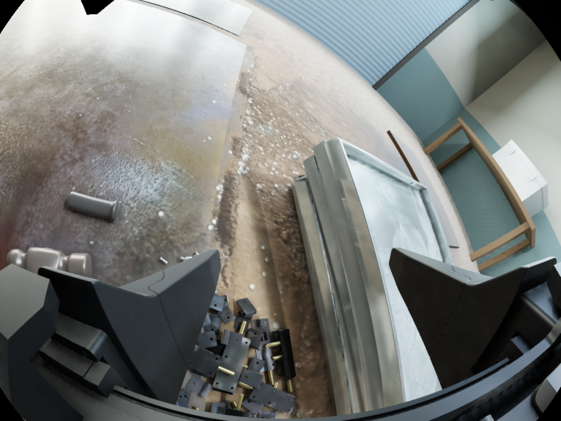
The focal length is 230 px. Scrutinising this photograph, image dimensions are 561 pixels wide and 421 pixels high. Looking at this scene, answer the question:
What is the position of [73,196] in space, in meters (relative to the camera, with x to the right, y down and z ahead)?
(-0.252, -0.017, 0.197)

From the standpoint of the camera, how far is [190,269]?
7.7 cm

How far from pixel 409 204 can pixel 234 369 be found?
0.490 metres

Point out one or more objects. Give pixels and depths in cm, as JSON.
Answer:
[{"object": "steel punch", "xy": [85, 205], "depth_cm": 20.5}, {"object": "latch keeper", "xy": [200, 384], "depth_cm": 20.2}, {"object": "barrel bolt", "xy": [263, 353], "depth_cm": 26.5}]

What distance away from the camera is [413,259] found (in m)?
0.085

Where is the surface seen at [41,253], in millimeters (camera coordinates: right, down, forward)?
(-246, 44, 139)

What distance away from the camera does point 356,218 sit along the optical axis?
29.3 centimetres

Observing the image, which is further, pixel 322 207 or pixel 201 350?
pixel 322 207

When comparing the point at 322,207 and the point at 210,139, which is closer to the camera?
the point at 322,207

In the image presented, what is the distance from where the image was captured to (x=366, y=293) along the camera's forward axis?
261 mm

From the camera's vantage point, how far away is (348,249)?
301 mm

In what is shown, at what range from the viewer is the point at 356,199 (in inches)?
11.78

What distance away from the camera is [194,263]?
84 mm

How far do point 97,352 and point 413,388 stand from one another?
0.396 meters

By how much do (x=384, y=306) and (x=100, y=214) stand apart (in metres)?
0.361

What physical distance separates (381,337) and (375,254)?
0.106 meters

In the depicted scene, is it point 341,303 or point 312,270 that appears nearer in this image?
point 341,303

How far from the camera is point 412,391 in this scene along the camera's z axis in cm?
22.7
